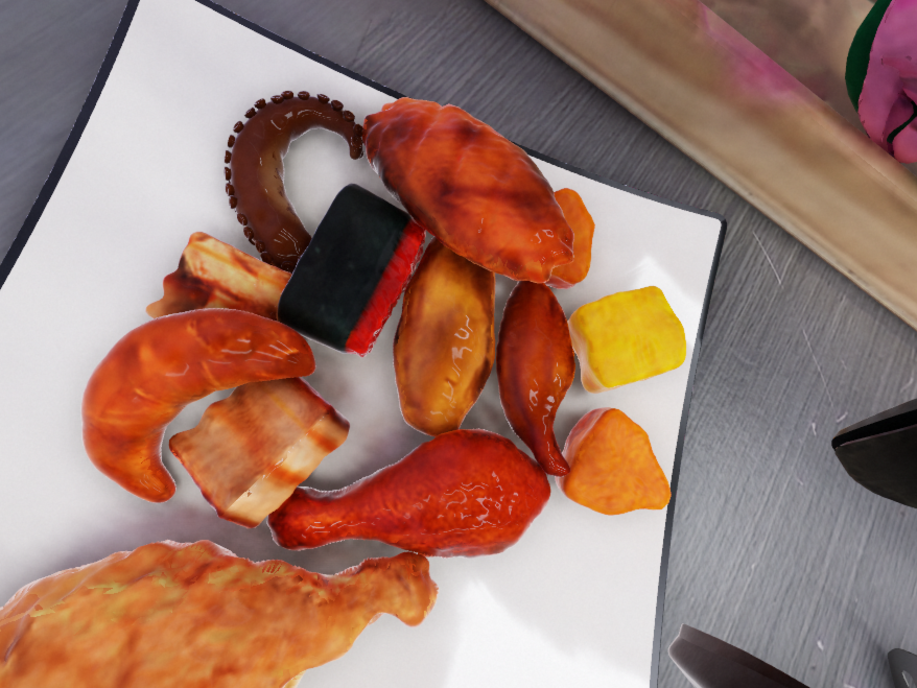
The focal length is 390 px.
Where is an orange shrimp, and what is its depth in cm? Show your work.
Position in the image: (169, 379)
Endpoints: (93, 465), (261, 316)
Size in the image = √((261 − 93)² + (465 − 316)²) = 225 px
Real size ≈ 5.6 cm
Depth = focal length × real size ÷ size in the image = 390 × 5.6 ÷ 225 = 9.7 cm
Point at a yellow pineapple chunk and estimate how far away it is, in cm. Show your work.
Position in the image: (600, 331)
Endpoints: (614, 293), (640, 380)
Size in the image = √((640 − 614)² + (380 − 293)²) = 91 px
Real size ≈ 2.9 cm
Depth = focal length × real size ÷ size in the image = 390 × 2.9 ÷ 91 = 12.4 cm
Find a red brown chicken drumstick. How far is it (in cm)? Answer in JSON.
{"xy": [491, 506], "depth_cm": 10.9}
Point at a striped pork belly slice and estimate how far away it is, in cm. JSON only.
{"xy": [282, 450], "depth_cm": 9.8}
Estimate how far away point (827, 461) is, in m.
0.178
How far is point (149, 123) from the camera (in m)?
0.122
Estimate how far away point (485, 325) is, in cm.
12.7
